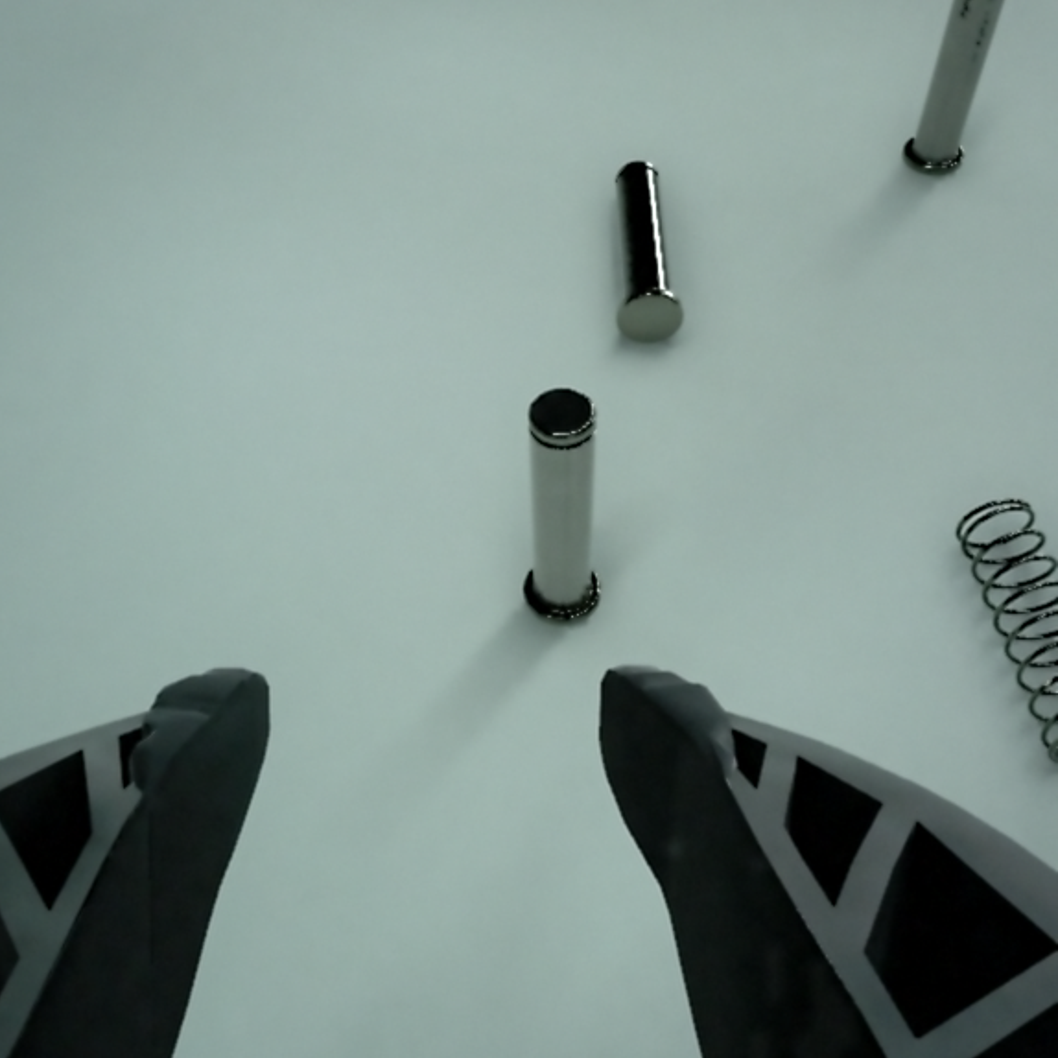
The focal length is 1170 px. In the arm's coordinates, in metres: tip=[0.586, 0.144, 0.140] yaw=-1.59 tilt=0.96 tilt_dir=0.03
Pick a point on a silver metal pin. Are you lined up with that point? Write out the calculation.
Silver metal pin: pixel (546, 585)
Spot straight below the gripper: (484, 996)
Gap right in the image ~ 0.015 m
Gap up in the image ~ 0.075 m
Image right, in the arm's axes = (cos(yaw), sin(yaw)) = (cos(-1.59), sin(-1.59)) = (-0.019, -1.000)
Image up, in the arm's axes = (-sin(yaw), cos(yaw)) = (1.000, -0.019)
Move = gap right * image right + gap up * image up = 0.015 * (-0.019, -1.000) + 0.075 * (1.000, -0.019) = (0.075, -0.016) m
New position = tip + move = (0.586, 0.144) + (0.075, -0.016) = (0.661, 0.128) m
Distance to move = sqrt(0.075**2 + (-0.016)**2) = 0.077 m
Lined up (within 0.02 m)? 0.077 >= 0.02, so no
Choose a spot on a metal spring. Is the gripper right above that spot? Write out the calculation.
Metal spring: pixel (1036, 587)
Spot straight below the gripper: (484, 996)
Gap right in the image ~ 0.108 m
Gap up in the image ~ 0.068 m
Image right, in the arm's axes = (cos(yaw), sin(yaw)) = (cos(-1.59), sin(-1.59)) = (-0.019, -1.000)
Image up, in the arm's axes = (-sin(yaw), cos(yaw)) = (1.000, -0.019)
Move = gap right * image right + gap up * image up = 0.108 * (-0.019, -1.000) + 0.068 * (1.000, -0.019) = (0.066, -0.109) m
New position = tip + move = (0.586, 0.144) + (0.066, -0.109) = (0.652, 0.035) m
Distance to move = sqrt(0.066**2 + (-0.109)**2) = 0.127 m
Lined up (within 0.02 m)? 0.127 >= 0.02, so no
